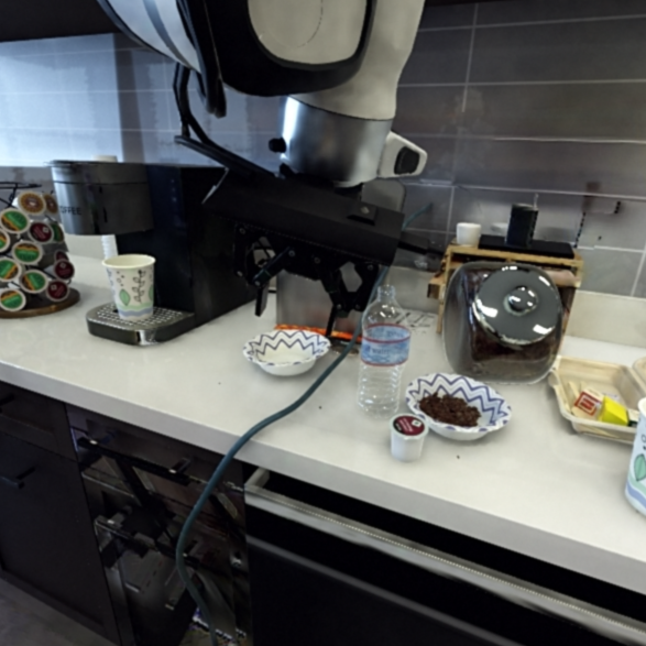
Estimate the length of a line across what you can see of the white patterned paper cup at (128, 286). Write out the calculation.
True span ≈ 13.4 cm
Edge pixels: (128, 255), (128, 321)
Apparent span = 321 - 255 = 66 px
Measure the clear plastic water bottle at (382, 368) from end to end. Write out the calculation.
True span ≈ 18.8 cm
Edge pixels: (379, 417), (389, 285)
Apparent span = √((389 - 379)² + (417 - 285)²) = 132 px
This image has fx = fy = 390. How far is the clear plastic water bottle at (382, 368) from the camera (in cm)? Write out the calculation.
Distance from the camera = focal length · true span / apparent span = 390 · 18.8 / 132 = 55.5 cm
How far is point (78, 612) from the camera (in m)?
0.949
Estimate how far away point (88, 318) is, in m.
0.772
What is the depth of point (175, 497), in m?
0.660
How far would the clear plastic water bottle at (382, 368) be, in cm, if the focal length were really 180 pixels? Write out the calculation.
Distance from the camera = focal length · true span / apparent span = 180 · 18.8 / 132 = 25.6 cm
